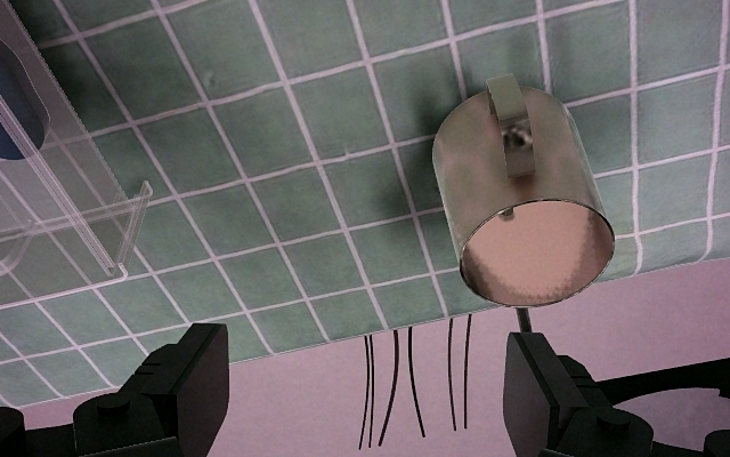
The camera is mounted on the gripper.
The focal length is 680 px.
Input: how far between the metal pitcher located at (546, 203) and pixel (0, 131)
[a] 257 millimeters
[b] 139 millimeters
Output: a
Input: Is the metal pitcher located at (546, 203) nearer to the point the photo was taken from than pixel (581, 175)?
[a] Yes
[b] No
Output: b
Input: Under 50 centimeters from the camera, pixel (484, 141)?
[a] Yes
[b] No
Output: a
